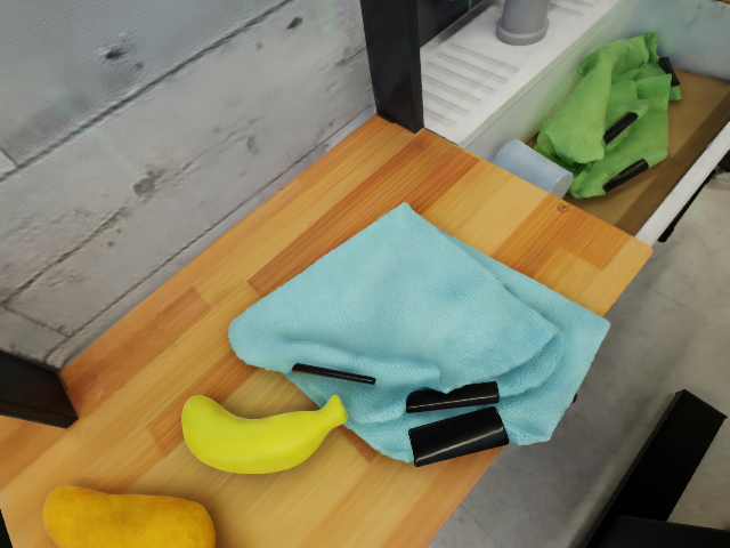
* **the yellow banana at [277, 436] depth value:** 19cm
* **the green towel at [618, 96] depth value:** 42cm
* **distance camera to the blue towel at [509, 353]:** 21cm
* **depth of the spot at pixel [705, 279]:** 80cm
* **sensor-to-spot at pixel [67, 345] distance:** 26cm
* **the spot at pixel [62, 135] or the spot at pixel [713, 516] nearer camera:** the spot at pixel [62, 135]
